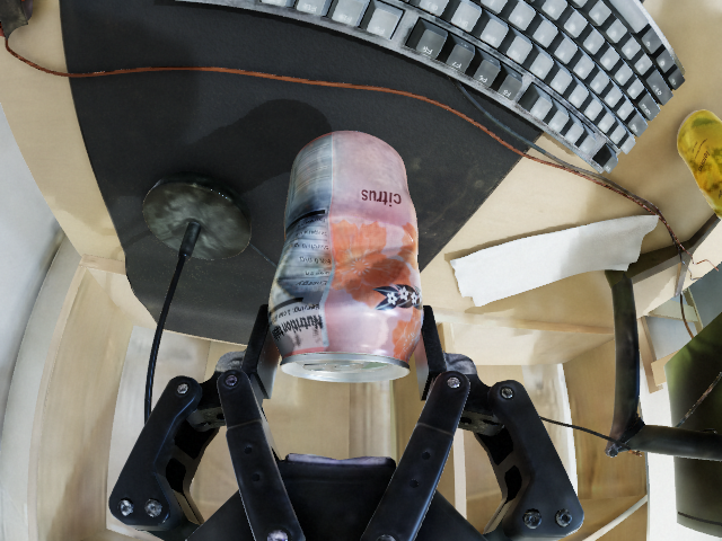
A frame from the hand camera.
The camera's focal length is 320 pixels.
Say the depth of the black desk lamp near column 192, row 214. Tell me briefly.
Measured from the camera, the black desk lamp near column 192, row 214 is 27.6cm away.
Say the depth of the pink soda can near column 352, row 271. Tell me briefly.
Measured from the camera, the pink soda can near column 352, row 271 is 12.2cm away.
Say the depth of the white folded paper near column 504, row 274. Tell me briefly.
Measured from the camera, the white folded paper near column 504, row 274 is 40.9cm away.
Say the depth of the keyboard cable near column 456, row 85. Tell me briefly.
Measured from the camera, the keyboard cable near column 456, row 85 is 18.8cm away.
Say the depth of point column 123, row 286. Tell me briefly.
Measured from the camera, point column 123, row 286 is 40.7cm away.
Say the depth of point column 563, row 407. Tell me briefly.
Measured from the camera, point column 563, row 407 is 79.5cm away.
